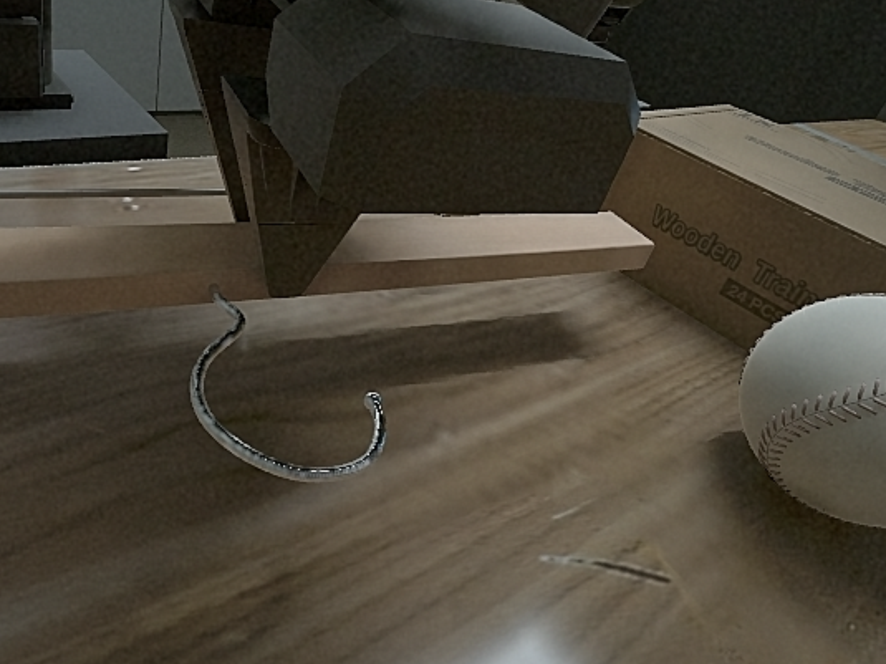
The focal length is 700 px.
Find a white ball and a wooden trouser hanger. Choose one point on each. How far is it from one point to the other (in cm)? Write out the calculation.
White ball: at (880, 446), depth ≈ 19.6 cm
Wooden trouser hanger: at (17, 274), depth ≈ 18.2 cm
Offset in the image plane ≈ 23.9 cm
Depth offset = 19.6 - 18.2 = 1.4 cm
Straight-line distance = sqrt(offset in the image plane^2 + depth offset^2) = sqrt(23.9^2 + 1.4^2) = 23.9 cm
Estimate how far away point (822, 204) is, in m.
0.294
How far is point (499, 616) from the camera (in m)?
0.178
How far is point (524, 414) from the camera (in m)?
0.247
